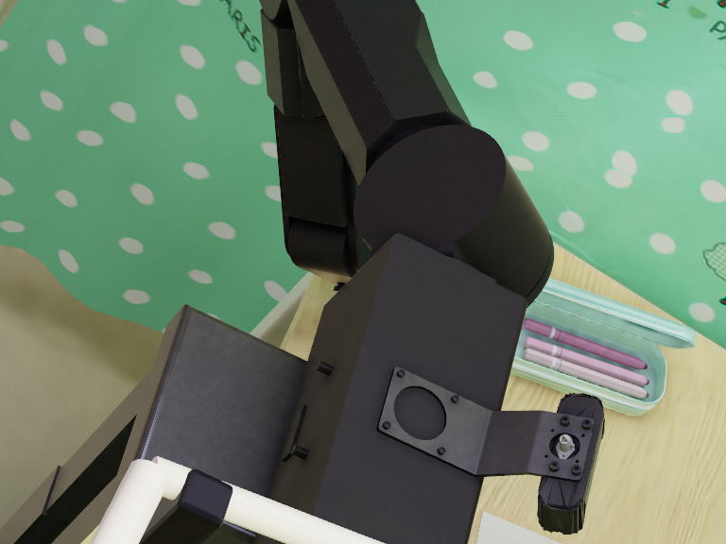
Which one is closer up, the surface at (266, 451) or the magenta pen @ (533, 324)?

The surface at (266, 451).

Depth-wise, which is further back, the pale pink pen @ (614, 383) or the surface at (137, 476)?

The pale pink pen @ (614, 383).

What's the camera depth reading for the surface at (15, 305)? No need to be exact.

3.4 metres.

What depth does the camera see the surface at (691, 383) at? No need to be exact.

2.8 metres.

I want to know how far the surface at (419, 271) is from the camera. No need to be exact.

2.0 metres.

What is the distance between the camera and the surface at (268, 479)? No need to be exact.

2.0 metres.

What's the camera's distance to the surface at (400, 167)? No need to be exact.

2.1 metres.

